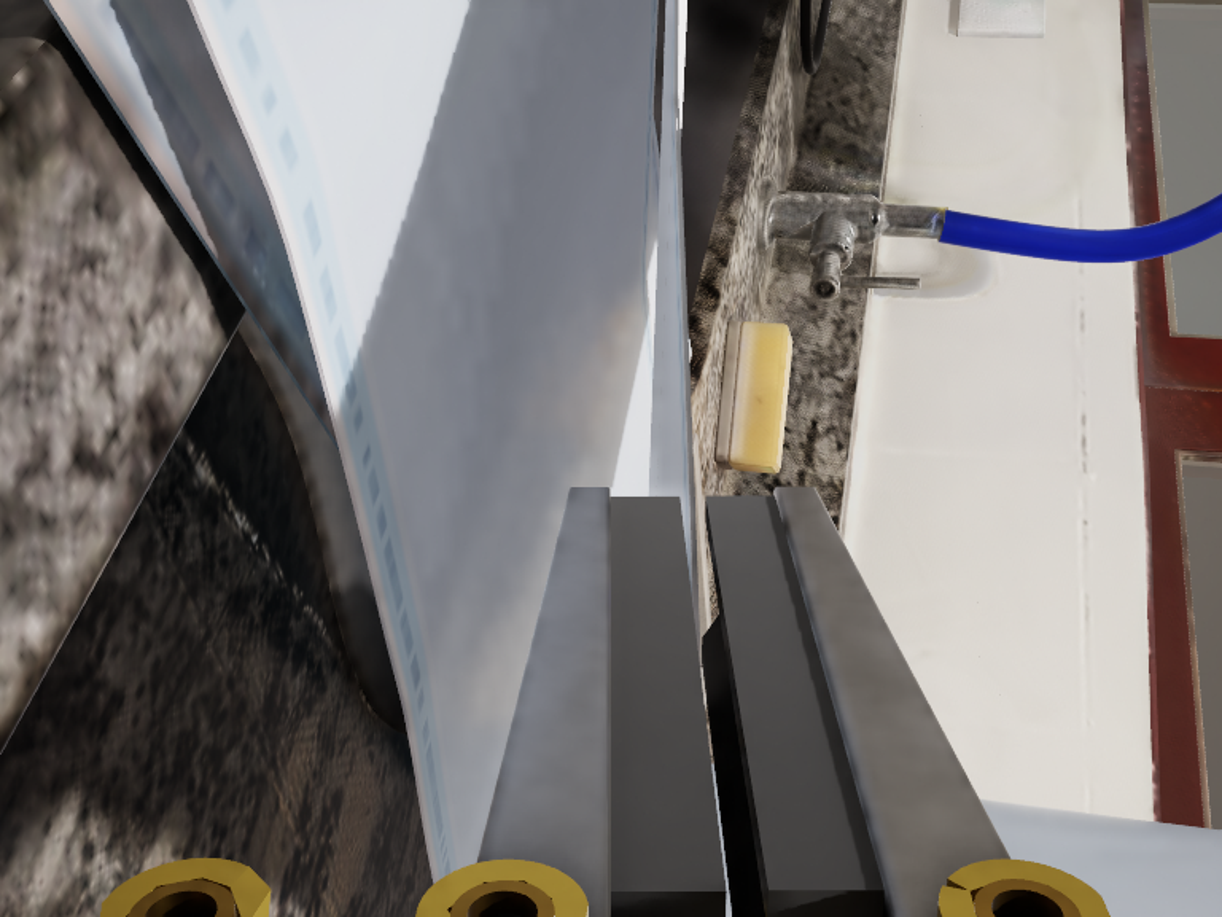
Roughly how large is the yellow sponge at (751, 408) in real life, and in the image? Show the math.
Real size ≈ 8.2 cm
Edges: (746, 470), (760, 321)
Apparent size = √((760 - 746)² + (470 - 321)²) = 150 px
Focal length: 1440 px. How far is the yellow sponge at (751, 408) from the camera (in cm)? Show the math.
Depth = focal length × real size / apparent size = 1440 × 8.2 / 150 = 78.7 cm
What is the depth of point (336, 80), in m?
0.177
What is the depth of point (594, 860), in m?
0.095
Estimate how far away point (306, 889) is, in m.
0.279
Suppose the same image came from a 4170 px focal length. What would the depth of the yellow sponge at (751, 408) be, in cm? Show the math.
Depth = focal length × real size / apparent size = 4170 × 8.2 / 150 = 228.0 cm
